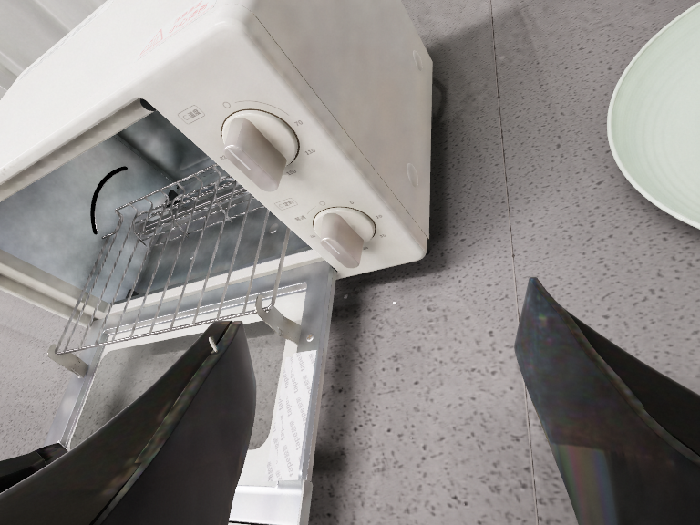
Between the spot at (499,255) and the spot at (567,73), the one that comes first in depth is the spot at (499,255).
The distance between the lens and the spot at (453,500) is 23.8 cm.
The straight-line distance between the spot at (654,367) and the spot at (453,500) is 11.7 cm.
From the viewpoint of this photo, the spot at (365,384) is 30.3 cm away.
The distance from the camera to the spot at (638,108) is 28.1 cm.
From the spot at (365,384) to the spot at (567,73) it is 27.0 cm.
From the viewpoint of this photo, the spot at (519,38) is 39.6 cm away.
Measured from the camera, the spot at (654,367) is 22.0 cm away.
